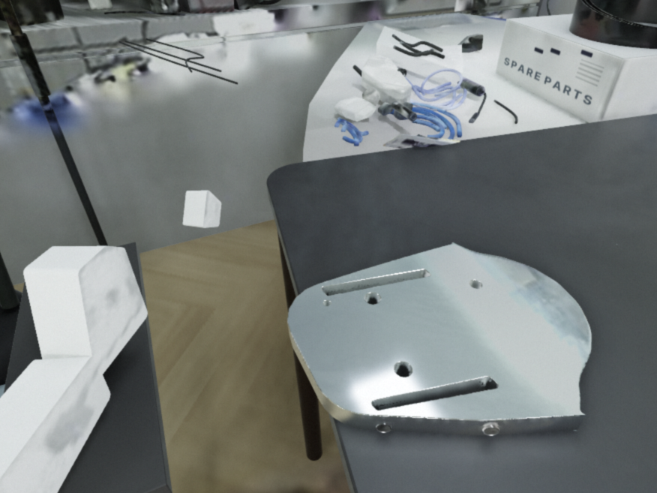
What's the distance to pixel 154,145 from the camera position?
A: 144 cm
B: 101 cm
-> A
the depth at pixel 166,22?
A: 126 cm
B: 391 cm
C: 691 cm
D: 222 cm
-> A
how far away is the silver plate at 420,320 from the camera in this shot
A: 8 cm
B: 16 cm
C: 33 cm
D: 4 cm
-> C
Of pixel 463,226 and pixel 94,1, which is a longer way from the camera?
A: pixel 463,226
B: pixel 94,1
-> B
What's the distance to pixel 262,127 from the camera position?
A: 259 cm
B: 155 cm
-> B
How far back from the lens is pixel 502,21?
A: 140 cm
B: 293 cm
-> A
